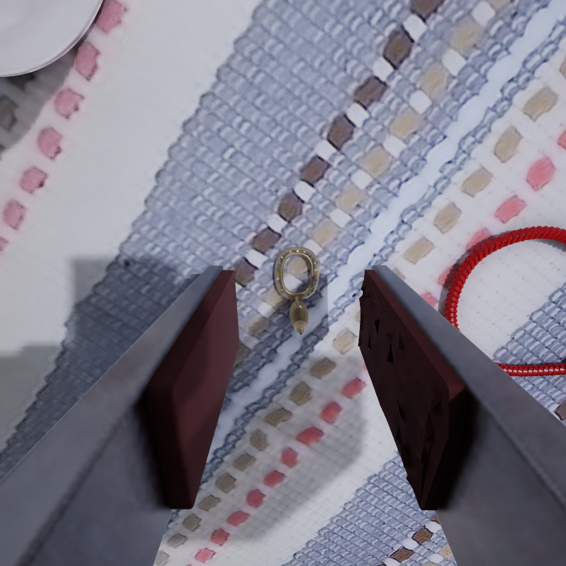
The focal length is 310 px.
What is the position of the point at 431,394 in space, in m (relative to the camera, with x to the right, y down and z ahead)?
(0.018, 0.014, 0.037)

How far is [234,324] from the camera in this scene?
7.4 centimetres

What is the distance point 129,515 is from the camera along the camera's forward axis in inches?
1.26

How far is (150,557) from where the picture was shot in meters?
0.037

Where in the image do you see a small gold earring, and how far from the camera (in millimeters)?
(300, 324), 99 millimeters

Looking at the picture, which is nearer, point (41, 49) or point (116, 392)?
point (116, 392)

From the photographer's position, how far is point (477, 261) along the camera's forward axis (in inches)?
3.73

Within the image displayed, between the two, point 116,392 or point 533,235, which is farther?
point 533,235

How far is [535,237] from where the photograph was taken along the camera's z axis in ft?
0.300

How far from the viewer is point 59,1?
7.5 centimetres

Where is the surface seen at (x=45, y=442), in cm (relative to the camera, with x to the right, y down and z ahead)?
(-2.1, 1.4, 2.8)

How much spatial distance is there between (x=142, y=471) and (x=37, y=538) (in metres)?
0.014

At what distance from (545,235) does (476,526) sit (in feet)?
0.303

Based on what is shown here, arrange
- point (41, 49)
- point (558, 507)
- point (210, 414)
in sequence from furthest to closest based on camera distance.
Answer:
point (41, 49)
point (210, 414)
point (558, 507)

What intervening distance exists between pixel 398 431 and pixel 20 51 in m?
0.124

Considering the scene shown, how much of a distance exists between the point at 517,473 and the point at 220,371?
4.7 cm

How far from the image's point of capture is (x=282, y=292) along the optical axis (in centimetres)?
10.1

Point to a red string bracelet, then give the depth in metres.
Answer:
(562,234), 0.091 metres

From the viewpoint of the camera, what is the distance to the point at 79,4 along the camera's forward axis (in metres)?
0.077
